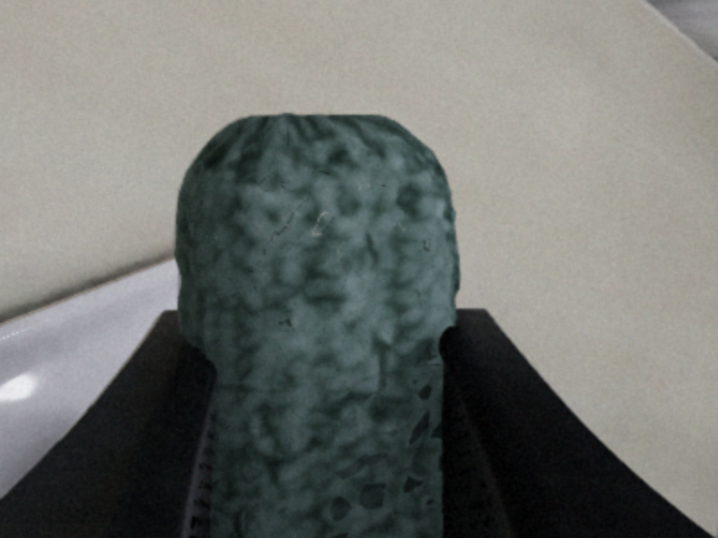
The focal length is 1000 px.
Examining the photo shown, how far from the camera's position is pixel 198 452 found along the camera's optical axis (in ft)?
0.279

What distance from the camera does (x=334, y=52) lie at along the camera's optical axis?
0.476m

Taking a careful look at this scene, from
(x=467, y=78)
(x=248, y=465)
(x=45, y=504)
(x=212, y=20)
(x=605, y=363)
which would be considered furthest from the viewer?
(x=605, y=363)

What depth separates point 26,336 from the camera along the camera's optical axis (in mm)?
349

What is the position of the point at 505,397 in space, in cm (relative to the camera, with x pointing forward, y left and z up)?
(9.1, -1.3, -1.2)

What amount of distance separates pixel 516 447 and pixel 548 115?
552 mm

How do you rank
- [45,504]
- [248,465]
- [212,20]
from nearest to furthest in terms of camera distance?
[45,504] → [248,465] → [212,20]

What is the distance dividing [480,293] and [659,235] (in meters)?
0.219

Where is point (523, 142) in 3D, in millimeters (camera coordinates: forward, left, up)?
(597, -96, 73)

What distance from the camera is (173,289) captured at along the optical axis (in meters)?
0.405

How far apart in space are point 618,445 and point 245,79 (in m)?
0.415

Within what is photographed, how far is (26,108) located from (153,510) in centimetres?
31.4

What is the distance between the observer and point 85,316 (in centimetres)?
36.8

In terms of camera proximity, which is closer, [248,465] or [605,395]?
[248,465]

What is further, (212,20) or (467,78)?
(467,78)

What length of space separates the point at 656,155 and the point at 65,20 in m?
0.471

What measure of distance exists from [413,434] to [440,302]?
14 mm

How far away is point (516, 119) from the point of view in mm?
590

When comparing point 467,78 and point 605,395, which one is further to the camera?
point 605,395

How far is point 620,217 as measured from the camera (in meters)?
0.689

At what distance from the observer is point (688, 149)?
2.483 feet

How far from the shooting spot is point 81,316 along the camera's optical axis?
366 mm

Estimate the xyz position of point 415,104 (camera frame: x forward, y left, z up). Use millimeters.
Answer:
(522, -29, 84)
